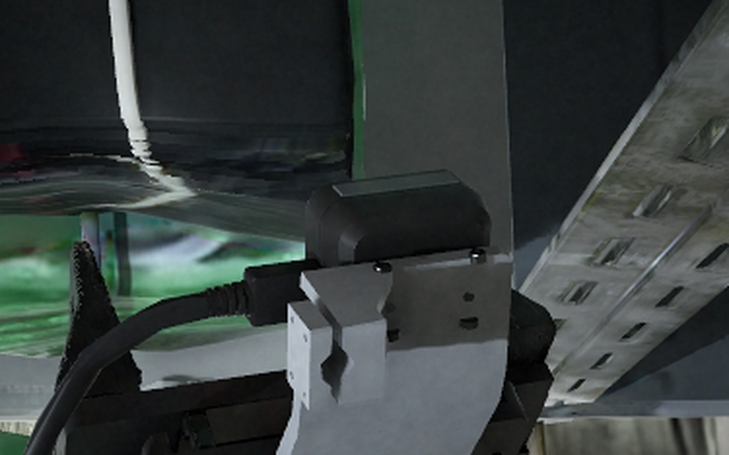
sensor-to-spot at pixel (331, 300) distance (centimetres): 36.1
measured depth of the spot at pixel (461, 329) (centimetres): 38.9
depth at the spot at pixel (459, 454) (centimetres): 41.5
more remote of the spot at pixel (347, 113) and the spot at pixel (471, 294): spot at pixel (347, 113)
